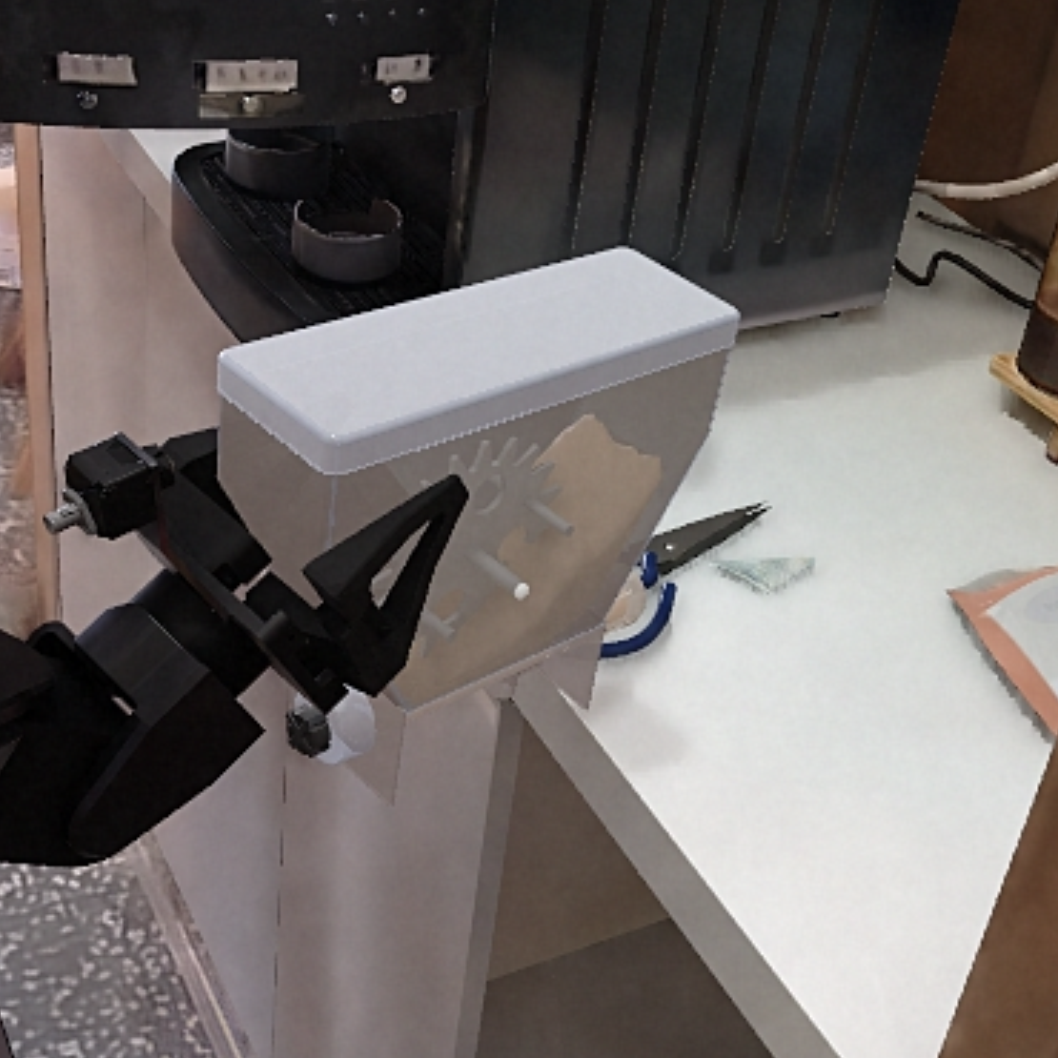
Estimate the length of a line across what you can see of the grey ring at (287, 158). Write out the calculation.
Physical span: about 7.0 cm
Opposite edges: (225, 165), (328, 165)
Apparent span = 328 - 225 = 103 px
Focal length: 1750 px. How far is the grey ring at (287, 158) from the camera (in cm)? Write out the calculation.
Distance from the camera = focal length * physical span / apparent span = 1750 * 7.0 / 103 = 118.9 cm
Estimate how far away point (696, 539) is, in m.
1.035
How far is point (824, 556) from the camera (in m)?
1.048
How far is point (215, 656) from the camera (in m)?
0.664
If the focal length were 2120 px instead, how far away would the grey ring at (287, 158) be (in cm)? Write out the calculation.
Distance from the camera = focal length * physical span / apparent span = 2120 * 7.0 / 103 = 144.1 cm
